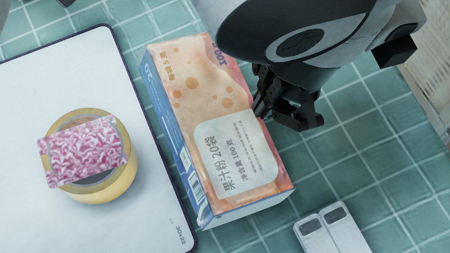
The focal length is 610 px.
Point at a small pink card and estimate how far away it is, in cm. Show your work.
Position in the image: (78, 160)
Edge pixels: (51, 161), (119, 138)
Size in pixels = sqrt((119 - 51)^2 + (161 - 138)^2) = 72 px
Physical size: about 7.5 cm
Distance from the camera = focal length * physical size / size in pixels = 610 * 7.5 / 72 = 63.5 cm
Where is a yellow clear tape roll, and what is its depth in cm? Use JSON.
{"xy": [122, 182], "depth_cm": 65.5}
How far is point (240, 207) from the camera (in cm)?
61.7
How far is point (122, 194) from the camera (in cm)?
68.5
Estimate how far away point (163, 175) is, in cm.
69.0
